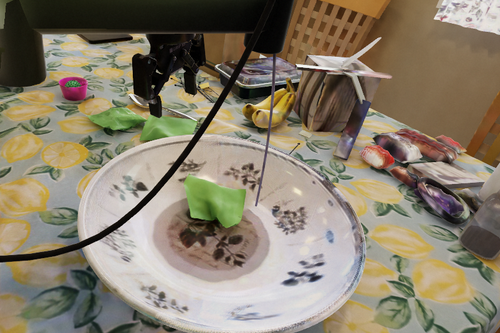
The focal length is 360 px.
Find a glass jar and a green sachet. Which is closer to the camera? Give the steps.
Glass jar: pixel (491, 232), depth ≈ 49.1 cm
Green sachet: pixel (121, 122), depth ≈ 68.8 cm
Compare the depths: 49.1 < 68.8
Answer: glass jar
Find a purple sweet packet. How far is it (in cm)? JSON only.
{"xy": [449, 207], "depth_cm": 56.8}
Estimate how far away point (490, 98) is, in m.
1.188
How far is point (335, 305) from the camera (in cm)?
33.8
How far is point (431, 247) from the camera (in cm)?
52.0
